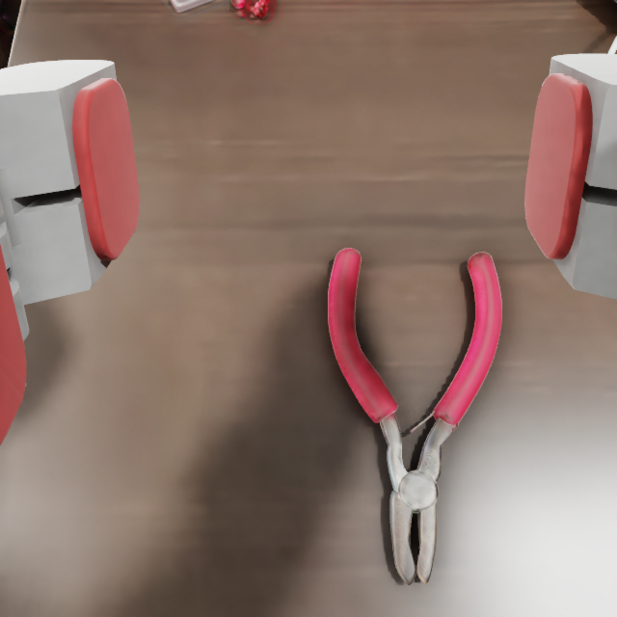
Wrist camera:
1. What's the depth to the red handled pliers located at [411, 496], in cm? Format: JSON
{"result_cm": 21.4}
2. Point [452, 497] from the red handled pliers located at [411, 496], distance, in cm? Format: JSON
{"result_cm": 1.7}
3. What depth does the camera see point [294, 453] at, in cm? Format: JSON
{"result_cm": 22.8}
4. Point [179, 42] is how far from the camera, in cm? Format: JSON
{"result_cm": 30.1}
